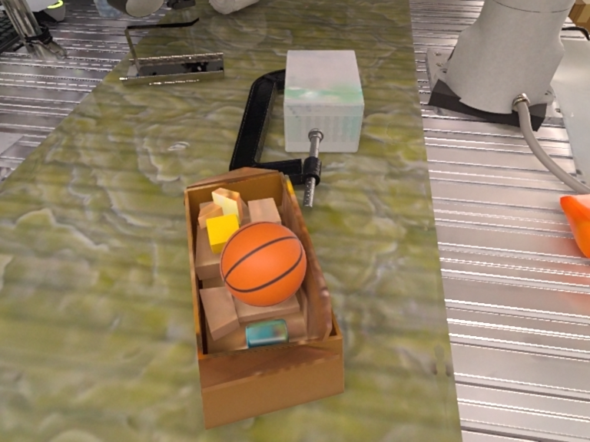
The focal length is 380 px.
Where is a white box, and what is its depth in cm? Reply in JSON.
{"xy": [311, 80], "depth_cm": 55.2}
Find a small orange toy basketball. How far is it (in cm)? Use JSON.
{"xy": [264, 258], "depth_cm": 24.3}
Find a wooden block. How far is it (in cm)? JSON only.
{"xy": [215, 303], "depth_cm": 28.0}
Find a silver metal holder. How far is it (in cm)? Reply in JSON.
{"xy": [198, 70], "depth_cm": 74.2}
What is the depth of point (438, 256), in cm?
45.1
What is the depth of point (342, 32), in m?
0.862
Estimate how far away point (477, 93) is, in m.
0.583
